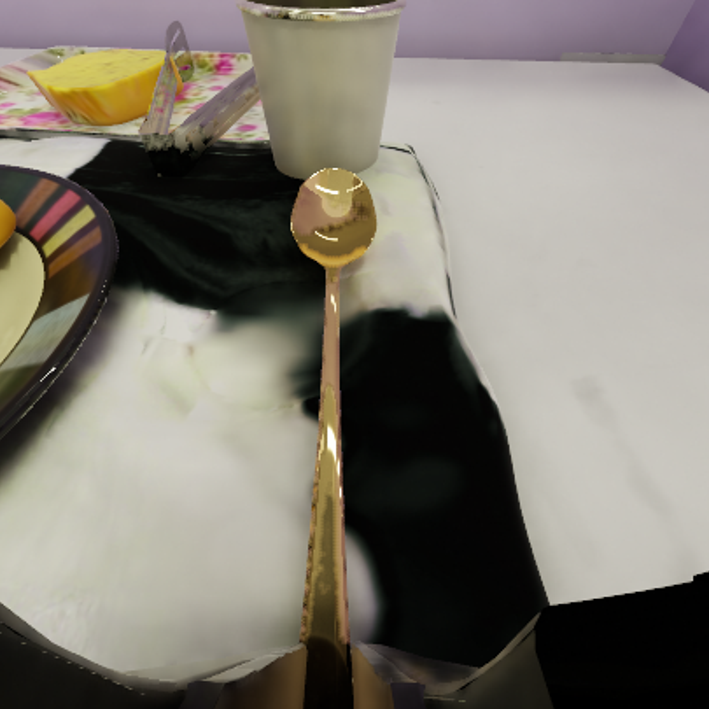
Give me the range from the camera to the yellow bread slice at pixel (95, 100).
0.25 m

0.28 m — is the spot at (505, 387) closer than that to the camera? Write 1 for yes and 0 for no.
1

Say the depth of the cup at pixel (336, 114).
0.16 m

